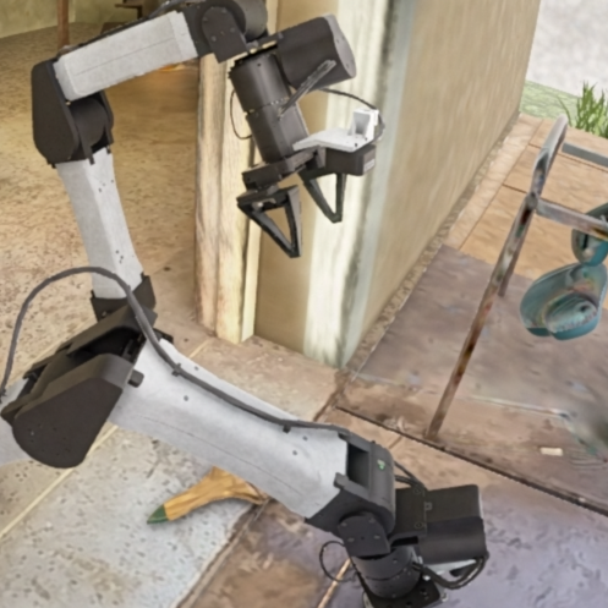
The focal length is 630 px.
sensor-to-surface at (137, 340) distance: 18.7in
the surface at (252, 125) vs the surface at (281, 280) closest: The surface at (252, 125)
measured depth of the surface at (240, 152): 33.3in
